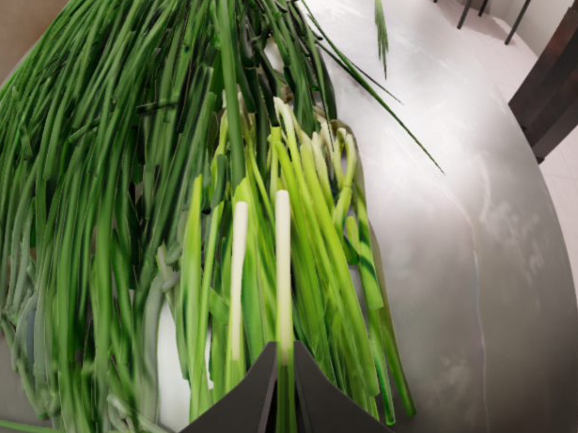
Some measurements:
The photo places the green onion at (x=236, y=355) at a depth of 108 mm.
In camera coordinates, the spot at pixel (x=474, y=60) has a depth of 254 mm.
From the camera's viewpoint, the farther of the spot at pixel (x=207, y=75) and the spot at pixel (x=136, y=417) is the spot at pixel (x=207, y=75).
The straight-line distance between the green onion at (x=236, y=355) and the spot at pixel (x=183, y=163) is 112 mm.
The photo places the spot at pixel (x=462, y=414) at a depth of 114 mm.
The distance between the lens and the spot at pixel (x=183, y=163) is 158 mm.
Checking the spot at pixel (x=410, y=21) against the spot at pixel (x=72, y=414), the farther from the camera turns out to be the spot at pixel (x=410, y=21).
